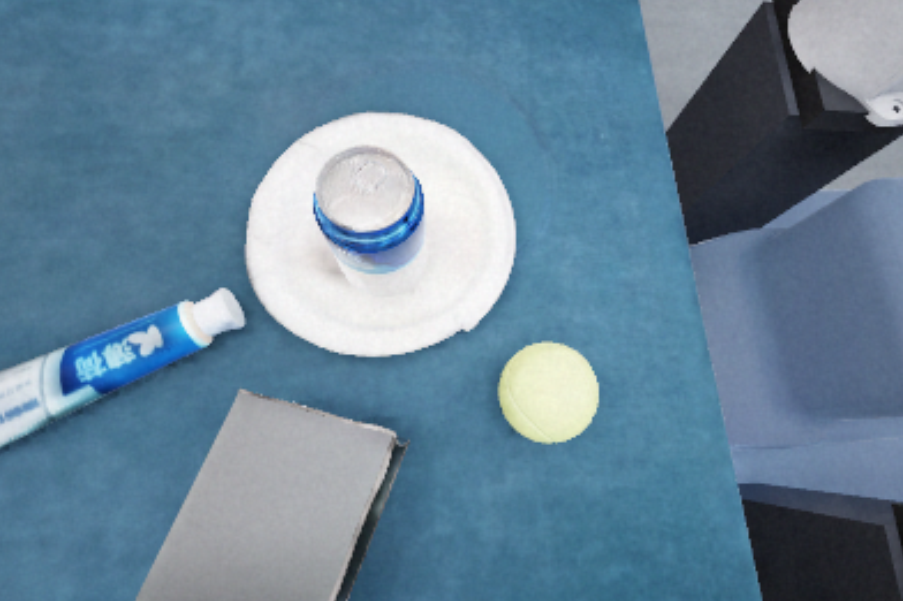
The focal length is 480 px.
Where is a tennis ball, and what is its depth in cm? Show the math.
Position in the image: (567, 401)
Opposite edges: (499, 392), (598, 392)
Size in pixels = 598 − 499 = 99 px
Real size ≈ 6.3 cm
Depth = focal length × real size / size in pixels = 480 × 6.3 / 99 = 30.5 cm
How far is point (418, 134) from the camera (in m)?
0.39
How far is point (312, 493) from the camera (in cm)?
23.8
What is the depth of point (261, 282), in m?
0.35
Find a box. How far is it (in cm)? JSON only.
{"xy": [229, 590], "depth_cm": 22.2}
